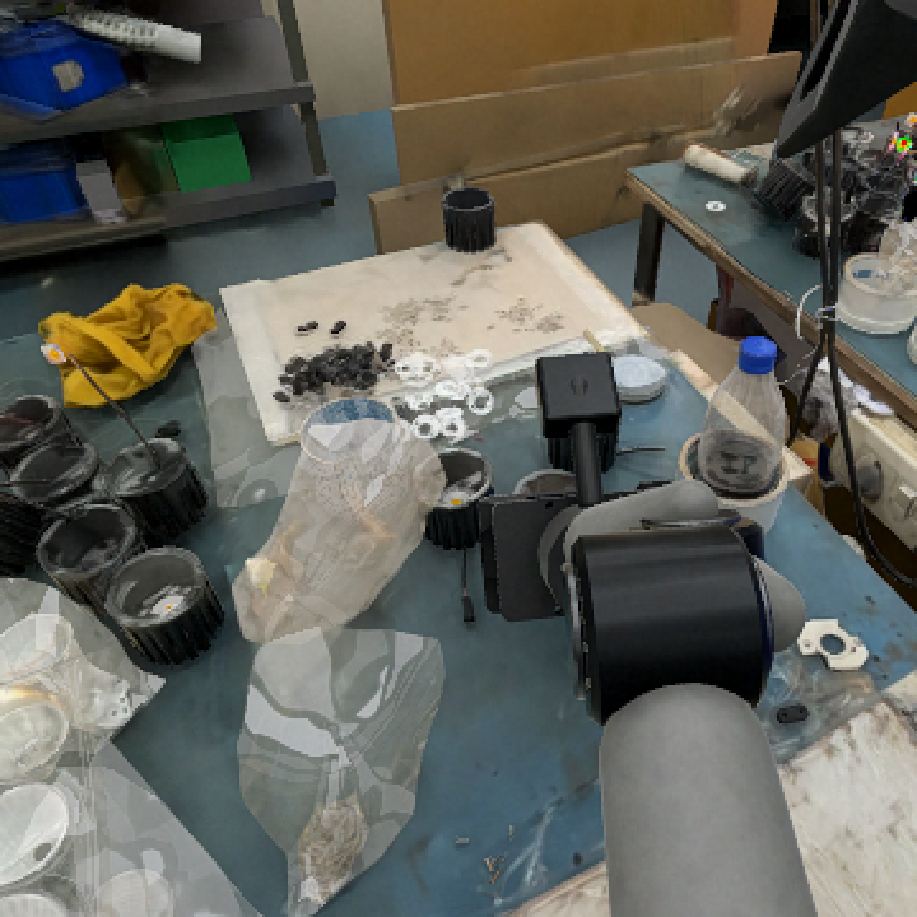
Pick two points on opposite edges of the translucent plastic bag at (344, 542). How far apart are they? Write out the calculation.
Actual size ≈ 9.0 cm
Edge pixels: (280, 511), (399, 569)
Apparent size = √((399 − 280)² + (569 − 511)²) = 132 px
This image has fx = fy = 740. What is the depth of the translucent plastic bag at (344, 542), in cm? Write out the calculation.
Distance = focal length × actual size / apparent size = 740 × 9.0 / 132 = 50.5 cm
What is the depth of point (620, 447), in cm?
66.3
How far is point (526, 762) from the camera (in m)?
0.464
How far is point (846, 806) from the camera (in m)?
0.444
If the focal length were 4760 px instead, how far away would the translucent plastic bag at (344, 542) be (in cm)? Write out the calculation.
Distance = focal length × actual size / apparent size = 4760 × 9.0 / 132 = 324.5 cm
